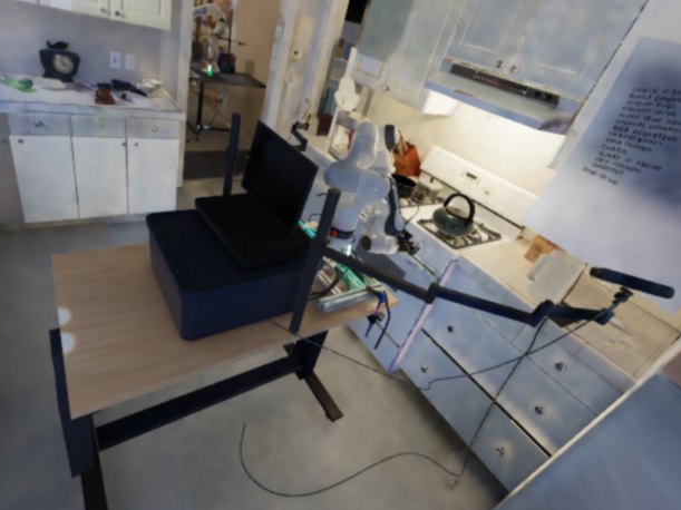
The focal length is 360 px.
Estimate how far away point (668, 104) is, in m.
1.317
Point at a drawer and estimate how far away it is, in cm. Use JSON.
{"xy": [504, 448], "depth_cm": 166.2}
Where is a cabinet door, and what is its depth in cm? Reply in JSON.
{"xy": [594, 26], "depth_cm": 147.0}
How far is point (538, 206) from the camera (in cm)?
166.8
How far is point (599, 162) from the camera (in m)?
1.502
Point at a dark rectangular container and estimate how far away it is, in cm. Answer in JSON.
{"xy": [215, 305], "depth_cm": 102.1}
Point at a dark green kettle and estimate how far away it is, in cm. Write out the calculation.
Location: (443, 225)
Endpoints: (442, 232), (472, 200)
Apparent span = √((472 - 442)² + (232 - 200)²) = 44 px
Actual span ≈ 20.9 cm
Distance from the camera = focal length · actual span / apparent span = 360 · 20.9 / 44 = 171.0 cm
